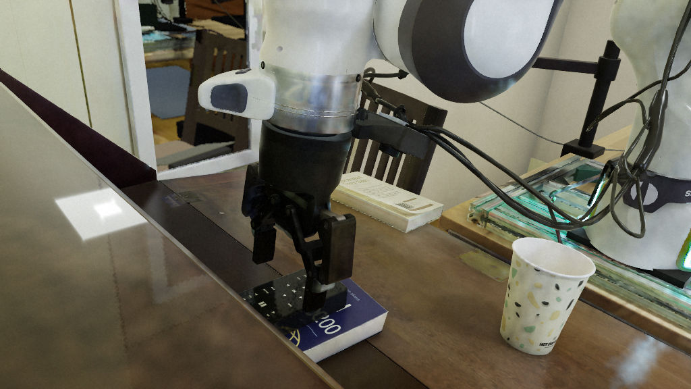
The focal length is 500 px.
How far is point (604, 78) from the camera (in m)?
1.176
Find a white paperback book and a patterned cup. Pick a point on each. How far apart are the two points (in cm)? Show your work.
White paperback book: at (418, 208), depth ≈ 85.8 cm
Patterned cup: at (531, 291), depth ≈ 53.3 cm
Difference across the image ≈ 10.7 cm
Depth difference = 85.8 − 53.3 = 32.5 cm
Total distance = √(difference across the image² + depth difference²) = √(10.7² + 32.5²) = 34.2 cm
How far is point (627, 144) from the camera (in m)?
0.732
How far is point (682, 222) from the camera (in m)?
0.706
